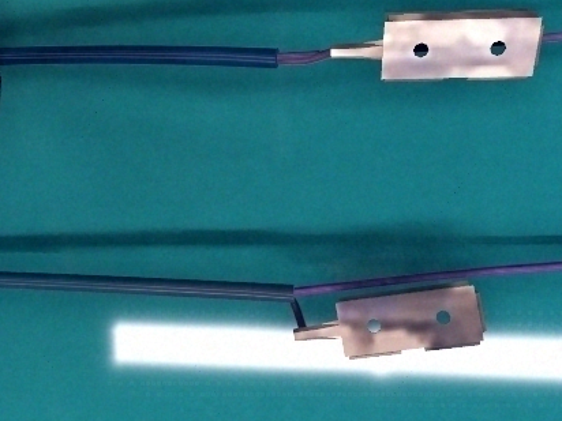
Which is farther out, the surface at x=497, y=11 or the surface at x=561, y=96?
A) the surface at x=561, y=96
B) the surface at x=497, y=11
A) the surface at x=561, y=96
Check whether the distance from the camera to the dark cable at x=419, y=320 exceeds 10 inches.
A) Yes
B) No
B) No
Of the surface at x=461, y=335 and the surface at x=483, y=384, which lies nearer to the camera?
A) the surface at x=483, y=384
B) the surface at x=461, y=335
B) the surface at x=461, y=335
